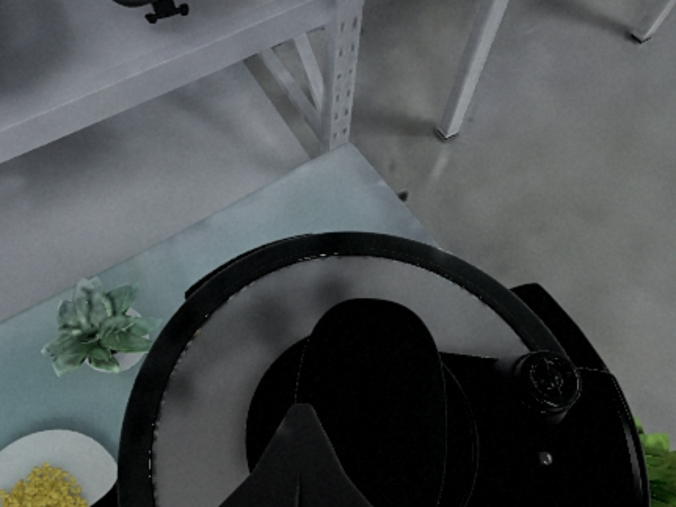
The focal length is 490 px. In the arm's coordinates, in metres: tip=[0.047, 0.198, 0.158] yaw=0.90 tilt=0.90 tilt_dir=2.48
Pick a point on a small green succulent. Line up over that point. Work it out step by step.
Small green succulent: at (98, 325)
Going straight down, the gripper lands at: (305, 454)
Error right in the picture ≈ -0.193 m
Error up in the picture ≈ 0.125 m
Picture right, in the arm's axes = (cos(yaw), sin(yaw)) = (cos(0.90), sin(0.90)) = (0.622, 0.783)
Picture up, in the arm's axes = (-sin(yaw), cos(yaw)) = (-0.783, 0.622)
Move = error right × picture right + error up × picture up = -0.193 × (0.622, 0.783) + 0.125 × (-0.783, 0.622) = (-0.218, -0.073) m
Goal = tip + move = (0.047, 0.198) + (-0.218, -0.073) = (-0.171, 0.125) m
Length of the move = √((-0.218)² + (-0.073)²) = 0.230 m
Lined up already (within 0.02 m)? 0.230 ≥ 0.02, so no
